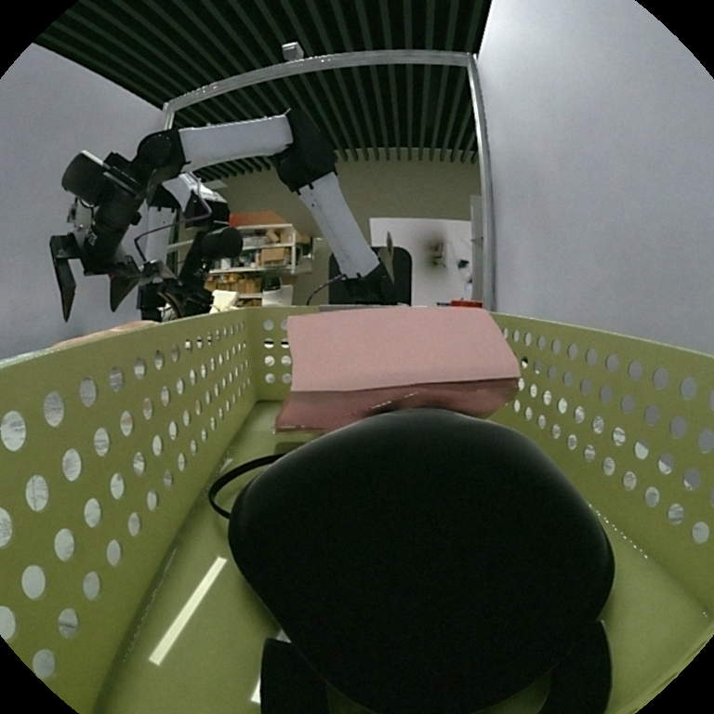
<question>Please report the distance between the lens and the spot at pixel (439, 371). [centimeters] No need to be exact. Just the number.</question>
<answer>14</answer>
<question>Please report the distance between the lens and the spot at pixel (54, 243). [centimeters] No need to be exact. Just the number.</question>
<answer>27</answer>
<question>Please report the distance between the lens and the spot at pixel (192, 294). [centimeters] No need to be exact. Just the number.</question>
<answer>51</answer>
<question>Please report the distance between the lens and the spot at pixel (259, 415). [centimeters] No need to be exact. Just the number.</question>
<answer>24</answer>
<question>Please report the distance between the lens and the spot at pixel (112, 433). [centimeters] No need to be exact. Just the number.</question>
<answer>7</answer>
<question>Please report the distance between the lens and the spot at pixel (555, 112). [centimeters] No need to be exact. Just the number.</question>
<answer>32</answer>
